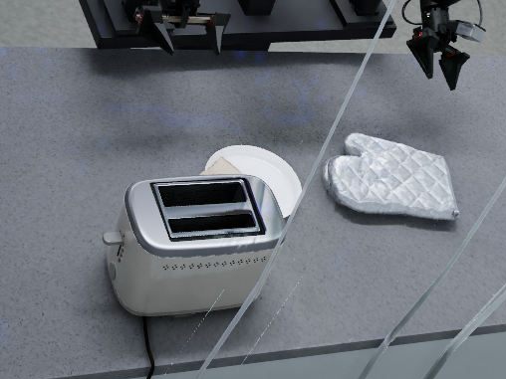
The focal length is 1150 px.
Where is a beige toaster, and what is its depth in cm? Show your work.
Position in the image: (159, 250)
Endpoints: (190, 175), (199, 312)
Size in pixels = √((199 - 190)² + (312 - 175)²) = 137 px
True size ≈ 23.1 cm
Depth = focal length · true size / size in pixels = 1150 · 23.1 / 137 = 193.9 cm
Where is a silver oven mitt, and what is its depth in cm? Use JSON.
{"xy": [404, 181], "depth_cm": 228.9}
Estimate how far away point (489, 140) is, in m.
2.528
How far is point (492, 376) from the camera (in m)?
2.420
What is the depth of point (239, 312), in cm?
176.8
